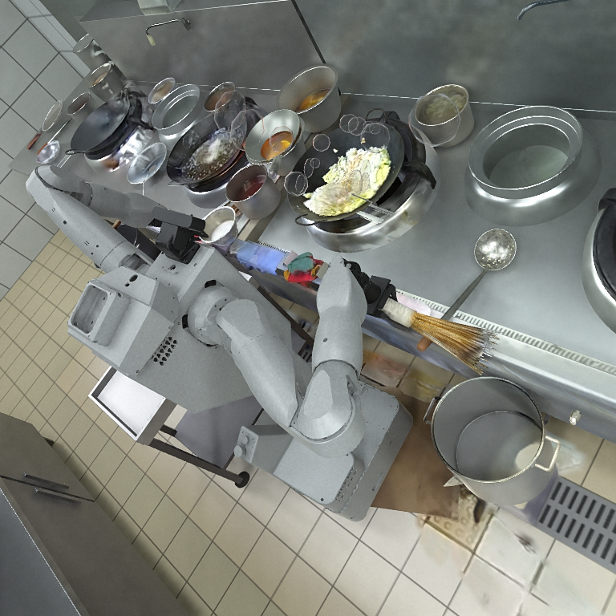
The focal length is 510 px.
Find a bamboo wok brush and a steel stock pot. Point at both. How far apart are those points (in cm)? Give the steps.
Bamboo wok brush: pixel (449, 338), depth ≈ 133.7 cm
Steel stock pot: pixel (511, 455), depth ≈ 164.1 cm
Offset in the image plane ≈ 48.5 cm
Depth offset = 164.1 − 133.7 = 30.4 cm
Distance = √(offset in the image plane² + depth offset²) = √(48.5² + 30.4²) = 57.2 cm
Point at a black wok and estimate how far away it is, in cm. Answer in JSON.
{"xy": [395, 144], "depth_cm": 180.0}
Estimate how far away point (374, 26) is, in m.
1.84
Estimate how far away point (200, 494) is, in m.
2.53
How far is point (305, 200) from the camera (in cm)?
190.6
